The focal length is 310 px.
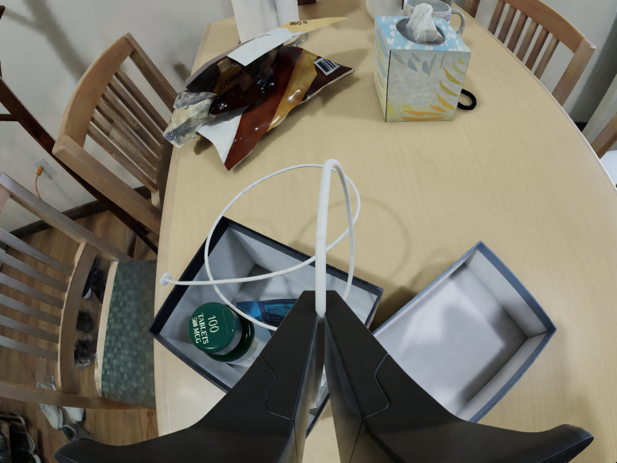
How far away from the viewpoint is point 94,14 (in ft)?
1.988

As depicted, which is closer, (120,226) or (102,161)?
(102,161)

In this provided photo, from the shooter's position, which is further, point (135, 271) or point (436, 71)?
point (135, 271)

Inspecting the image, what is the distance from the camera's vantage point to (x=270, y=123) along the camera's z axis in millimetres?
422

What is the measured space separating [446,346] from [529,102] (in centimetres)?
48.1

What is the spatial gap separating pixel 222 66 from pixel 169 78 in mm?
745

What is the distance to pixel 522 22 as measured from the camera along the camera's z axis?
0.581 metres

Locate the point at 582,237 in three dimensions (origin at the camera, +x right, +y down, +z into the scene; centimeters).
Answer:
(38.6, 0.9, 30.7)

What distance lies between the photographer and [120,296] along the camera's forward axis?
682mm

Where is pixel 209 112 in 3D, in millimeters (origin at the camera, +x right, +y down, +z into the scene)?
(-146, -176, 411)

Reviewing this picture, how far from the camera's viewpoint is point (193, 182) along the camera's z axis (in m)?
0.426

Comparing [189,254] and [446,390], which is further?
[189,254]

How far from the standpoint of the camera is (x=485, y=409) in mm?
204

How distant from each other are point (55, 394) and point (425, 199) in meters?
0.849

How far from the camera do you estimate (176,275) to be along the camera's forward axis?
1.178 feet

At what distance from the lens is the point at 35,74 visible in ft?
2.261

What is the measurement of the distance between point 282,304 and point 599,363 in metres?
0.404
